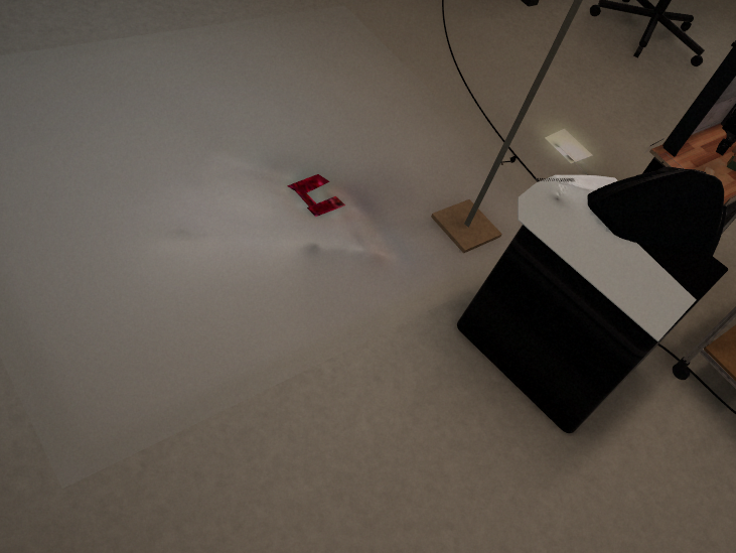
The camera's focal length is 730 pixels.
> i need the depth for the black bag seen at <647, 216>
Roughly 183 cm.
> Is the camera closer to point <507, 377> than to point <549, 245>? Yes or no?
No.
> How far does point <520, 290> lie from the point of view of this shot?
Roughly 192 cm.
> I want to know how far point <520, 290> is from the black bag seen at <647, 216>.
Roughly 38 cm.
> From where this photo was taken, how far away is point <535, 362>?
Roughly 200 cm.
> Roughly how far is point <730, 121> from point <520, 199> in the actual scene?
Roughly 67 cm.
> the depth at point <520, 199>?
Roughly 186 cm.
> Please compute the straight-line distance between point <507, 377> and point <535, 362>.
Roughly 13 cm.
